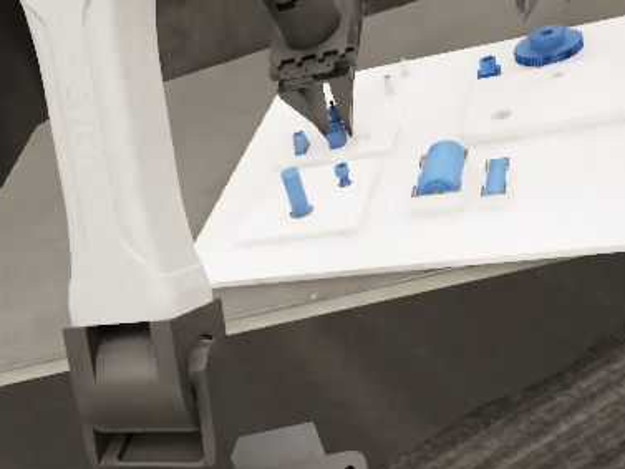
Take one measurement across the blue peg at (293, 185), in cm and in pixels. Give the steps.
True size: about 4.3 cm
Opposite edges: (288, 169), (303, 215)
Size in the image = sqrt((303 - 288)^2 + (215 - 169)^2) = 48 px
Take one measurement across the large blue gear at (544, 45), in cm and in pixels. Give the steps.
True size: about 6.4 cm
Opposite edges: (515, 45), (583, 45)
Size in the image = 583 - 515 = 68 px
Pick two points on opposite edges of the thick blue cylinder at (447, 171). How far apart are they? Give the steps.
True size: about 3.3 cm
Opposite edges: (422, 164), (462, 175)
Size in the image = sqrt((462 - 422)^2 + (175 - 164)^2) = 41 px
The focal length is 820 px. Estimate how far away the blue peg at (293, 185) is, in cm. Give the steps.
Distance from the camera = focal length * true size / size in the image = 820 * 4.3 / 48 = 73.5 cm
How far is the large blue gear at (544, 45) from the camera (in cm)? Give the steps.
Distance from the camera = focal length * true size / size in the image = 820 * 6.4 / 68 = 77.2 cm
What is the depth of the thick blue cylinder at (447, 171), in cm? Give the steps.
Distance from the camera = focal length * true size / size in the image = 820 * 3.3 / 41 = 66.0 cm
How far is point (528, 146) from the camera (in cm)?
69.0
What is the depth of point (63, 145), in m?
0.42
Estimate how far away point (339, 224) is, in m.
0.68
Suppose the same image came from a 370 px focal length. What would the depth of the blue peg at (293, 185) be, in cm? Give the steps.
Distance from the camera = focal length * true size / size in the image = 370 * 4.3 / 48 = 33.1 cm
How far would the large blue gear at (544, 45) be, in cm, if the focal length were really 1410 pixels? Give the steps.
Distance from the camera = focal length * true size / size in the image = 1410 * 6.4 / 68 = 132.7 cm
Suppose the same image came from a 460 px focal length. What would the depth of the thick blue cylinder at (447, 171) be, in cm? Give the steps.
Distance from the camera = focal length * true size / size in the image = 460 * 3.3 / 41 = 37.0 cm
